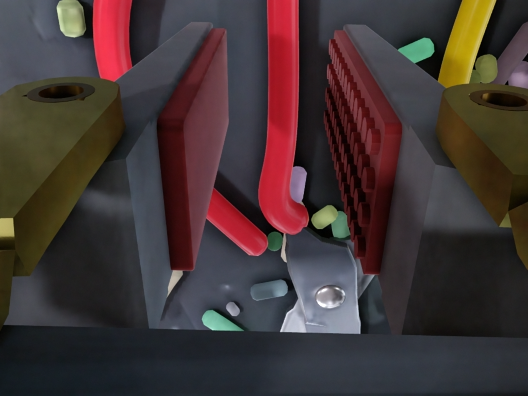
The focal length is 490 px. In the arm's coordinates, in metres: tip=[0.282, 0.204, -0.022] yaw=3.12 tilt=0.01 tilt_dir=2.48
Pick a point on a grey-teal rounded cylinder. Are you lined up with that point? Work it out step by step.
Grey-teal rounded cylinder: pixel (267, 292)
Where the gripper would land: (276, 50)
Gap right in the picture ≈ -0.001 m
Gap up in the picture ≈ -0.091 m
Picture right, in the arm's axes = (cos(yaw), sin(yaw)) = (cos(3.12), sin(3.12)) = (-1.000, 0.022)
Picture up, in the arm's axes = (-sin(yaw), cos(yaw)) = (-0.022, -1.000)
Move = gap right × picture right + gap up × picture up = -0.001 × (-1.000, 0.022) + (-0.091) × (-0.022, -1.000) = (0.003, 0.091) m
Target = tip + move = (0.282, 0.204) + (0.003, 0.091) = (0.285, 0.295) m
Length of the move = √(0.003² + 0.091²) = 0.091 m
Lined up (within 0.02 m)? 0.091 ≥ 0.02, so no
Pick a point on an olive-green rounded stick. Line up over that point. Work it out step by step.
Olive-green rounded stick: pixel (490, 71)
Where the gripper would land: (276, 50)
Gap right in the picture ≈ 0.062 m
Gap up in the picture ≈ -0.007 m
Picture right, in the arm's axes = (cos(yaw), sin(yaw)) = (cos(3.12), sin(3.12)) = (-1.000, 0.022)
Picture up, in the arm's axes = (-sin(yaw), cos(yaw)) = (-0.022, -1.000)
Move = gap right × picture right + gap up × picture up = 0.062 × (-1.000, 0.022) + (-0.007) × (-0.022, -1.000) = (-0.062, 0.008) m
Target = tip + move = (0.282, 0.204) + (-0.062, 0.008) = (0.220, 0.212) m
Length of the move = √((-0.062)² + 0.008²) = 0.063 m
Lined up before moving (within 0.02 m)? 0.063 ≥ 0.02, so no
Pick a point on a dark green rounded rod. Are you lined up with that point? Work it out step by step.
Dark green rounded rod: pixel (275, 240)
Where the gripper would land: (276, 50)
Gap right in the picture ≈ 0.001 m
Gap up in the picture ≈ -0.068 m
Picture right, in the arm's axes = (cos(yaw), sin(yaw)) = (cos(3.12), sin(3.12)) = (-1.000, 0.022)
Picture up, in the arm's axes = (-sin(yaw), cos(yaw)) = (-0.022, -1.000)
Move = gap right × picture right + gap up × picture up = 0.001 × (-1.000, 0.022) + (-0.068) × (-0.022, -1.000) = (0.000, 0.068) m
Target = tip + move = (0.282, 0.204) + (0.000, 0.068) = (0.282, 0.272) m
Length of the move = √(0.000² + 0.068²) = 0.068 m
Lined up (within 0.02 m)? 0.068 ≥ 0.02, so no
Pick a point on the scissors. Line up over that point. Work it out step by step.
Scissors: pixel (317, 270)
Where the gripper would land: (276, 50)
Gap right in the picture ≈ 0.017 m
Gap up in the picture ≈ -0.077 m
Picture right, in the arm's axes = (cos(yaw), sin(yaw)) = (cos(3.12), sin(3.12)) = (-1.000, 0.022)
Picture up, in the arm's axes = (-sin(yaw), cos(yaw)) = (-0.022, -1.000)
Move = gap right × picture right + gap up × picture up = 0.017 × (-1.000, 0.022) + (-0.077) × (-0.022, -1.000) = (-0.015, 0.077) m
Target = tip + move = (0.282, 0.204) + (-0.015, 0.077) = (0.267, 0.281) m
Length of the move = √((-0.015)² + 0.077²) = 0.078 m
Lined up before moving (within 0.02 m)? 0.078 ≥ 0.02, so no
